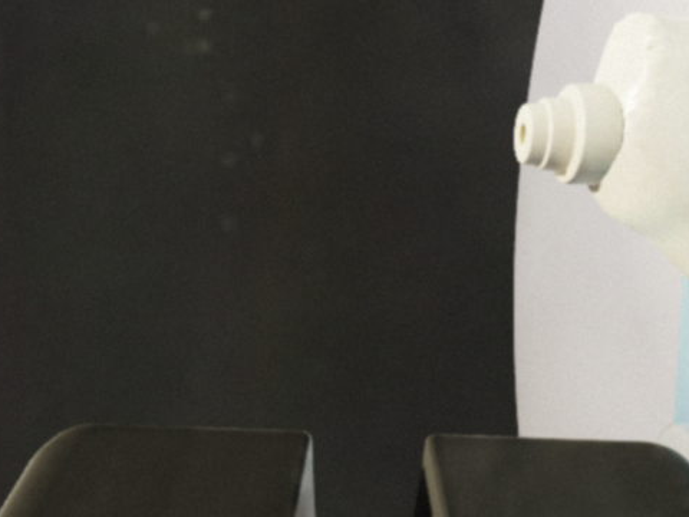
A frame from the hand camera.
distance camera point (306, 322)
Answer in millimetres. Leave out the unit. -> 978
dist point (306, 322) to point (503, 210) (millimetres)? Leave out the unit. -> 334
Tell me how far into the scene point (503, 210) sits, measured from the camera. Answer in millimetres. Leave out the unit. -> 997
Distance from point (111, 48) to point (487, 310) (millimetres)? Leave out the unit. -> 671
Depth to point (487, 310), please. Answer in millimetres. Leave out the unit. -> 989
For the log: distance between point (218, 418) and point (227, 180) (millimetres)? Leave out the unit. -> 344
